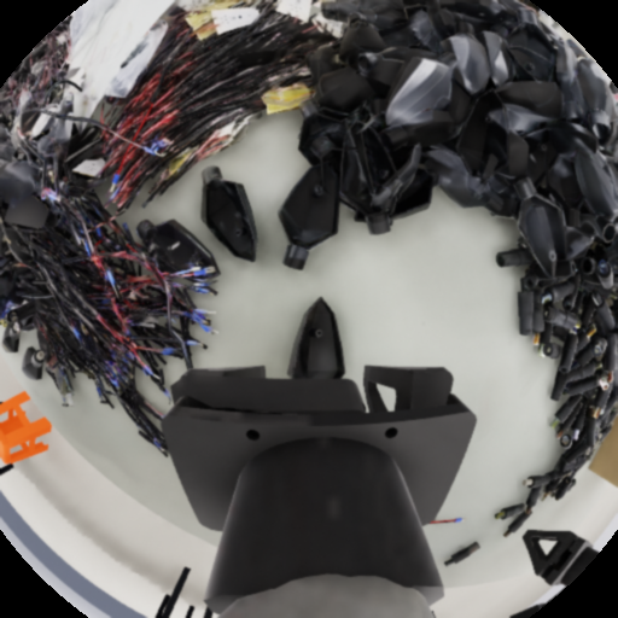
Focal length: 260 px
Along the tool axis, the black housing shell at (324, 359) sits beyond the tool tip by 36 millimetres.
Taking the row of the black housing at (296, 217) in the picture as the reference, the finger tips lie below it.
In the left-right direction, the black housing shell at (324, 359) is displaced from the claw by 8 millimetres to the right.
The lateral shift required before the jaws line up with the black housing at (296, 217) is 14 millimetres to the left.
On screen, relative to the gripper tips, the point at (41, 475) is lower.
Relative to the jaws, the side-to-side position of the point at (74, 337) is 255 millimetres to the left.
